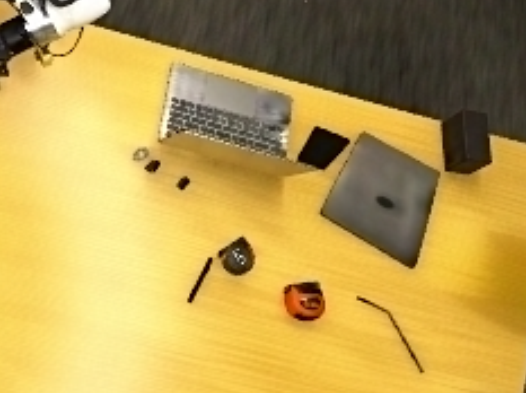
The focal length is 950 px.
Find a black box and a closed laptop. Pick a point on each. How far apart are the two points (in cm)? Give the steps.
Black box: pixel (459, 129), depth ≈ 229.2 cm
Closed laptop: pixel (389, 217), depth ≈ 221.5 cm
Difference across the image ≈ 27.8 cm
Depth difference = 229.2 − 221.5 = 7.7 cm
Distance = √(difference across the image² + depth difference²) = √(27.8² + 7.7²) = 28.8 cm
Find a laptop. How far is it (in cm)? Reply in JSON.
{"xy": [231, 123], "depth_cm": 220.8}
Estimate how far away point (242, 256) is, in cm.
204.7
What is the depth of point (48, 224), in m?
1.995
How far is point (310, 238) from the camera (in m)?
2.151
